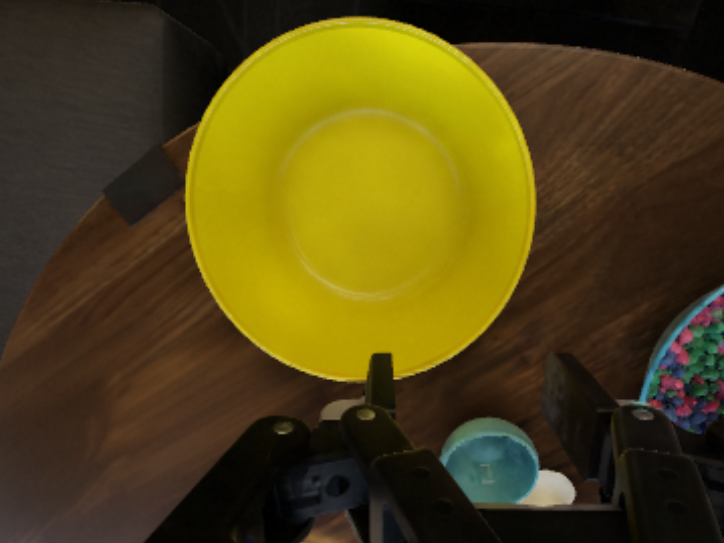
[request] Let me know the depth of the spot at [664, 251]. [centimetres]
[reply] 31.2
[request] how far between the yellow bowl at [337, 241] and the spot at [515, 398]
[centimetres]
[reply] 15.6
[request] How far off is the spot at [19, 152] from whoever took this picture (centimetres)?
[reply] 106.7
